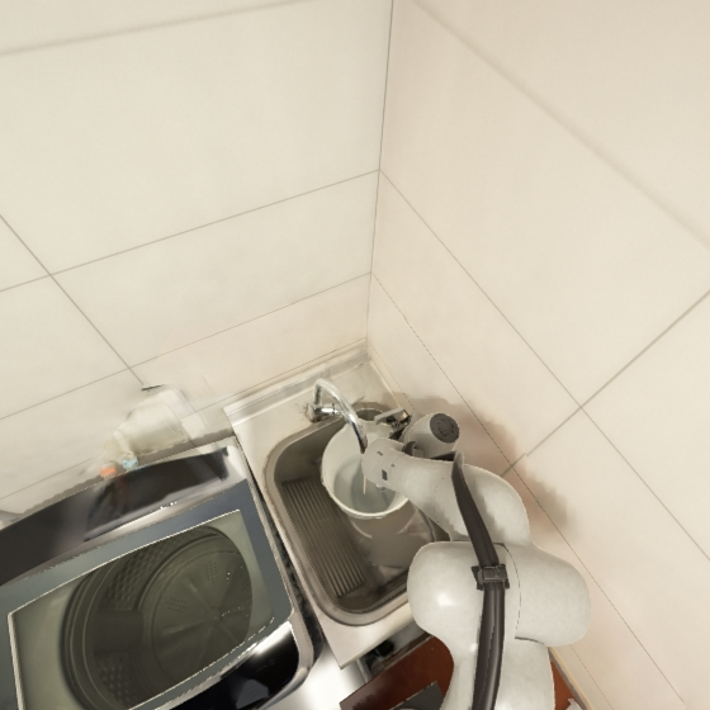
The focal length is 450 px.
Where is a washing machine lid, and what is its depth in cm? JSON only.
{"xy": [192, 577], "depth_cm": 105.6}
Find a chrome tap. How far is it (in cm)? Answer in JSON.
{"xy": [316, 408], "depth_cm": 125.9}
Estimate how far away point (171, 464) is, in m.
1.150
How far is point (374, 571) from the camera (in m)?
1.328
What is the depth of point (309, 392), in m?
1.398
